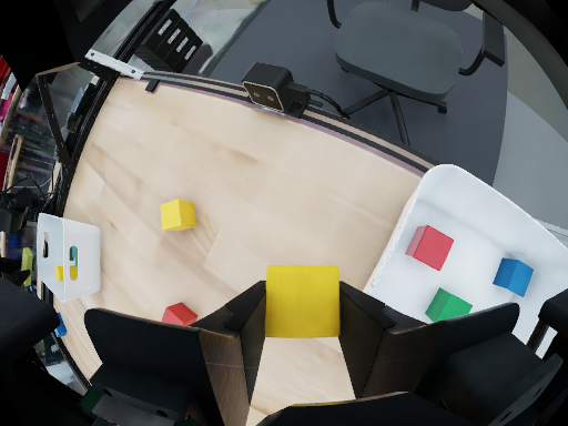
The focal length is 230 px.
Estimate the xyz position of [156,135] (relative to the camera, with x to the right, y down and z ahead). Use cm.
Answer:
(-19.0, -11.5, 29.8)

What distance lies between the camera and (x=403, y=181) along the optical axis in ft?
0.675

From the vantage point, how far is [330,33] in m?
1.192

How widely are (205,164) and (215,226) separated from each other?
77 millimetres

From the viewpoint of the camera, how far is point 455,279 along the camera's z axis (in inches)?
7.09

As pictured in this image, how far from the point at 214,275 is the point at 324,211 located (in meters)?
0.141

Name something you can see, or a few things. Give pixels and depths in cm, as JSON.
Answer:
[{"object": "yellow cube", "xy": [293, 287], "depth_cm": 9.0}, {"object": "red cube", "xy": [434, 245], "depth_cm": 16.4}, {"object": "blue cube", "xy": [510, 281], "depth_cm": 13.7}, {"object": "white bin", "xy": [87, 256], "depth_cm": 28.5}]

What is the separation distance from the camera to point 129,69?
0.321 meters

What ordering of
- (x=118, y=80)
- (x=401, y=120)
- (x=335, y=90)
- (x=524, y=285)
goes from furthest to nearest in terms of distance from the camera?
(x=335, y=90), (x=401, y=120), (x=118, y=80), (x=524, y=285)

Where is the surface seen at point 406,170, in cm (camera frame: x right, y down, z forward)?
(12.1, -4.2, 20.6)

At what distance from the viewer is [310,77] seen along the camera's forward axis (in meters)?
1.197

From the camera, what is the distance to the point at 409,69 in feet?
1.971

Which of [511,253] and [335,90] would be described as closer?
[511,253]

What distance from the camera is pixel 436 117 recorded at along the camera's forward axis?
38.85 inches

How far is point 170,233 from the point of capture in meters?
0.273

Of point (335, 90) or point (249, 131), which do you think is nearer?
point (249, 131)

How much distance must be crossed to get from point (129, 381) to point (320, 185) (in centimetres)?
21.7

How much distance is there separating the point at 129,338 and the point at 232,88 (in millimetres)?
304
